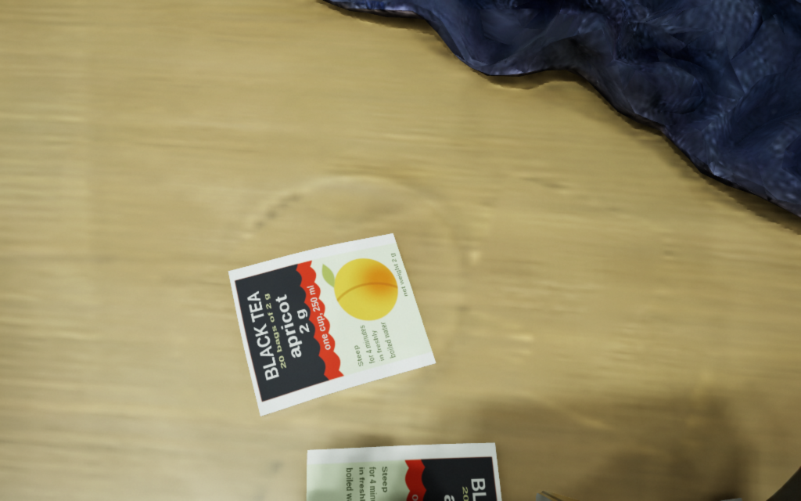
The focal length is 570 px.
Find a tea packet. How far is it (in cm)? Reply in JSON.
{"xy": [328, 301], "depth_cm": 21.6}
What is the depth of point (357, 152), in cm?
25.0
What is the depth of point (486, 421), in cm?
20.0
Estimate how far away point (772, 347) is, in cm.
21.1
